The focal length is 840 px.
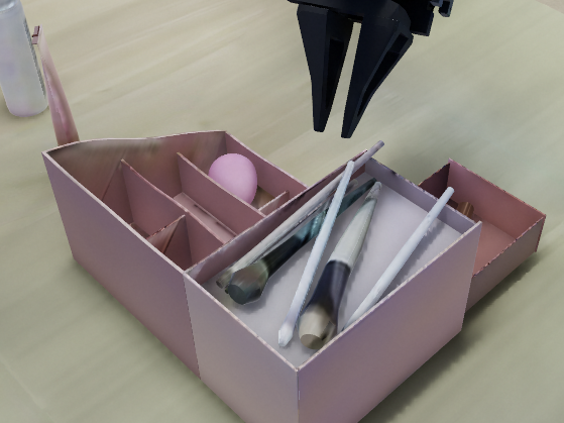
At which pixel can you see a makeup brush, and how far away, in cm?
(260, 272), 51.1 cm

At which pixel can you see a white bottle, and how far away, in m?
(15, 40), 0.752 m

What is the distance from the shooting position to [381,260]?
0.538 m

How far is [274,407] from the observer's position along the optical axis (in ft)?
1.664

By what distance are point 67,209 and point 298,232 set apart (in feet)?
0.608

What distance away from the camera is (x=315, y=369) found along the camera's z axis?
1.546 ft

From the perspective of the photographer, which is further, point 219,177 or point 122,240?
point 219,177

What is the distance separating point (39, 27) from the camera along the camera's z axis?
66.1 centimetres

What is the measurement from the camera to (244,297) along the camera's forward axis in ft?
1.649

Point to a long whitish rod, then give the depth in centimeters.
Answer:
(310,270), 51.6 centimeters

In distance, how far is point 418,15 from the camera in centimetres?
53.0

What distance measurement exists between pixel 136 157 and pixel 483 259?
0.282 m

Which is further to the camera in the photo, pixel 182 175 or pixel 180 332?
pixel 182 175

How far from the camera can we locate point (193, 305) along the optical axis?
52.3cm

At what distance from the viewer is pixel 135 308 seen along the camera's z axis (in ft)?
2.022

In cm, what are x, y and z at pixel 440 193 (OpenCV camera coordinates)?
(13.0, -1.5, 69.3)

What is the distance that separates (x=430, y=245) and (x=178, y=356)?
196 mm

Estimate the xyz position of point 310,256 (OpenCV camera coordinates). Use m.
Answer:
(0.018, 0.028, 0.524)

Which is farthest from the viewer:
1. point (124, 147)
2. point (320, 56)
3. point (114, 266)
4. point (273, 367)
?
point (124, 147)

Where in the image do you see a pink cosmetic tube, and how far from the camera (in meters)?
(58, 111), 0.691 meters

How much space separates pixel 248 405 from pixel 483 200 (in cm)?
26.0
